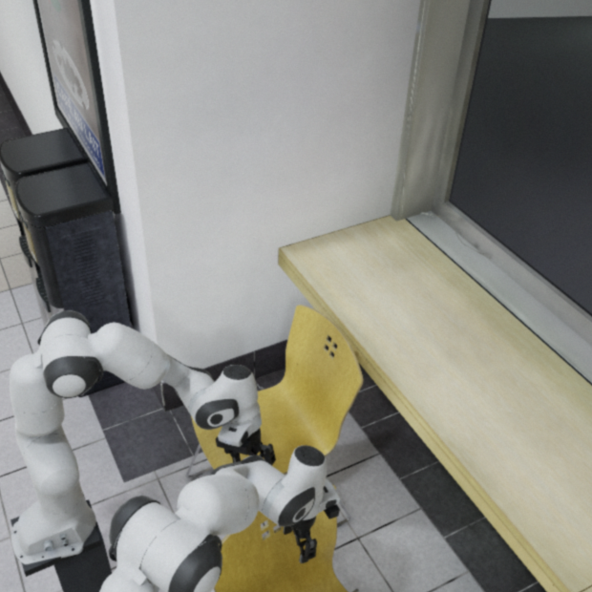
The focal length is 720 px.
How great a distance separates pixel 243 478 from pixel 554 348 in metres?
1.583

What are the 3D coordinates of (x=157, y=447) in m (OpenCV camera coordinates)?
(-0.599, 0.652, 3.098)

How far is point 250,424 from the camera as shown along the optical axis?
1.830 metres

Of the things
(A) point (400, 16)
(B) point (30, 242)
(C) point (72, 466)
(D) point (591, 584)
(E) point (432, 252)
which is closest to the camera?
(C) point (72, 466)

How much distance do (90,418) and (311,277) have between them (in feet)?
3.988

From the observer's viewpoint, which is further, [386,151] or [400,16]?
[386,151]

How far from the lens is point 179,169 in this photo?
2.522 metres

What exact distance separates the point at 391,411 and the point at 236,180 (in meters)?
1.312

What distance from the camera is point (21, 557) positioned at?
188.7 centimetres

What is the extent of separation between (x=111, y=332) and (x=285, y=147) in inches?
53.06

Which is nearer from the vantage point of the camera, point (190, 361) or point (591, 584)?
point (591, 584)

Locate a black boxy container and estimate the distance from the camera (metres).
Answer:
(66, 218), 2.696 metres

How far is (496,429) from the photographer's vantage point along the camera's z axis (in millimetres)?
2305

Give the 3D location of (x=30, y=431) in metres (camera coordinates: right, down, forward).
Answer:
(-0.605, 0.308, 1.625)

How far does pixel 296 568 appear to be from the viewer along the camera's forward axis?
212.1 centimetres

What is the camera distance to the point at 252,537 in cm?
194.9

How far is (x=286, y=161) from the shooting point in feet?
8.976

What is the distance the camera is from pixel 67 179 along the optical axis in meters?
2.830
